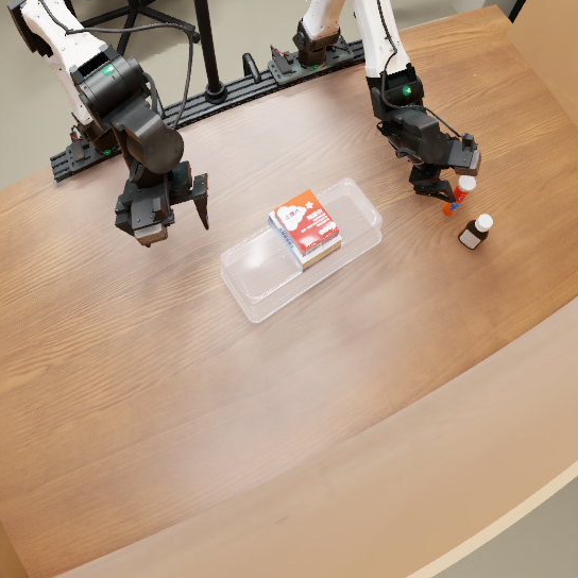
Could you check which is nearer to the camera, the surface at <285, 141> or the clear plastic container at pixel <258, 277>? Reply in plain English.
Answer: Between the clear plastic container at pixel <258, 277> and the surface at <285, 141>, the nearer to the camera turns out to be the clear plastic container at pixel <258, 277>.
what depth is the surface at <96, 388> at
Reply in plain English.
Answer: The picture puts the surface at <96, 388> at a depth of 94.0 cm.
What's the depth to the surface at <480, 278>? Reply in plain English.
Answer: The camera is separated from the surface at <480, 278> by 98.3 cm.
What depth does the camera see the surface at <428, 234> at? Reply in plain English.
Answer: Relative to the camera, the surface at <428, 234> sits at a depth of 101.0 cm.
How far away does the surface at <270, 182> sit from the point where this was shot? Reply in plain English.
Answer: The camera is separated from the surface at <270, 182> by 104.4 cm.
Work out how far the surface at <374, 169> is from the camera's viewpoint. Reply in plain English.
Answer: Judging by eye, the surface at <374, 169> is 105.0 cm from the camera.
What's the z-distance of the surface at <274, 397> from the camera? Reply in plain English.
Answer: The surface at <274, 397> is at a depth of 93.3 cm.
